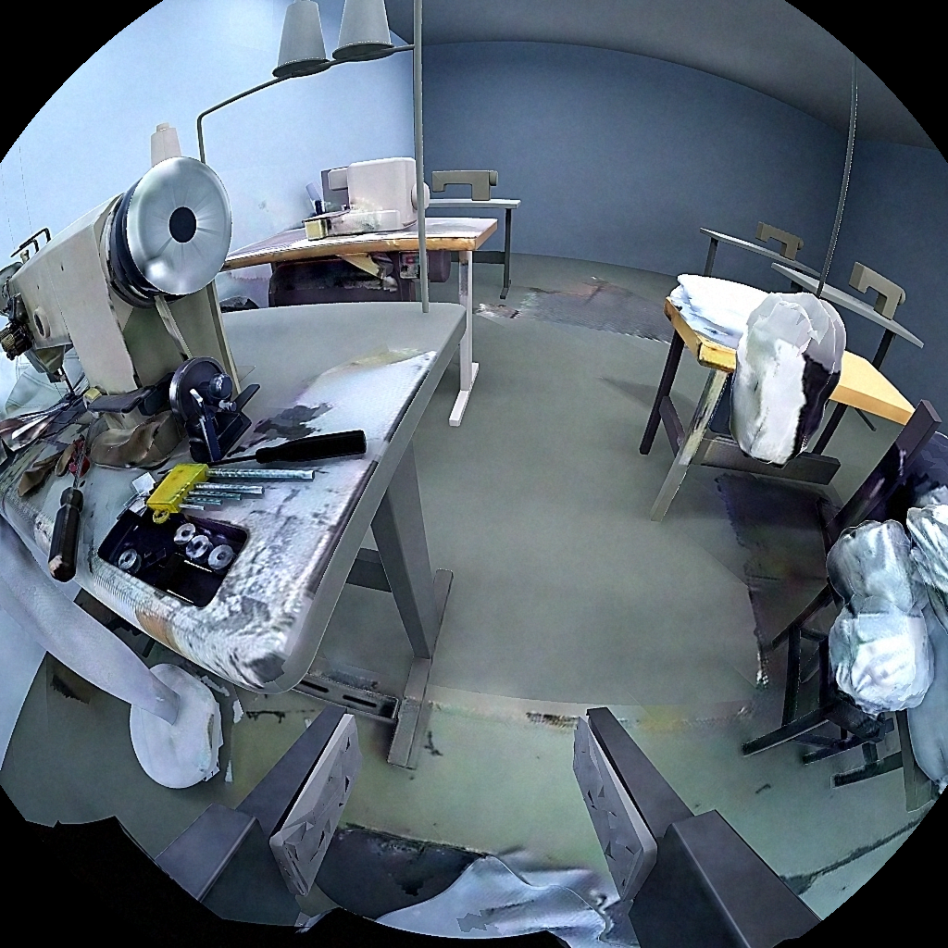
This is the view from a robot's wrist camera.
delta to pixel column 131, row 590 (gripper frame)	Left 251 mm; down 23 mm; forward 135 mm
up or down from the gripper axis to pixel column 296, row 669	Down
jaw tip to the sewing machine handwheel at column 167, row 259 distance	381 mm
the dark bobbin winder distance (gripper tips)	381 mm
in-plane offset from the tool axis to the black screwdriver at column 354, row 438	Left 92 mm; up 95 mm
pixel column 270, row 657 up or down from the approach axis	Down
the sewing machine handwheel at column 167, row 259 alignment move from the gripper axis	Left 256 mm; up 244 mm
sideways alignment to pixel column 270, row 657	Left 116 mm
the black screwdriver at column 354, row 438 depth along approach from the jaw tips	224 mm
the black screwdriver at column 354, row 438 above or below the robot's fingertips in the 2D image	Above
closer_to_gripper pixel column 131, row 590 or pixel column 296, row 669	Pixel column 296, row 669
